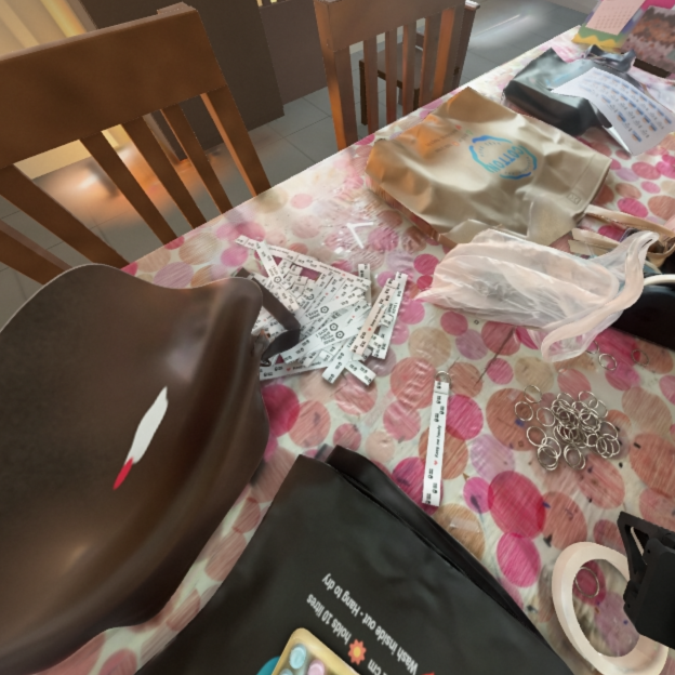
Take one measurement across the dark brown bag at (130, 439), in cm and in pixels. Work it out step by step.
Real size ~ 32.2 cm
Opposite edges: (130, 273), (130, 626)
Apparent size = 626 - 273 = 353 px
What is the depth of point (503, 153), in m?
0.561
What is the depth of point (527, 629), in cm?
27.2
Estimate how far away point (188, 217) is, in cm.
58.5
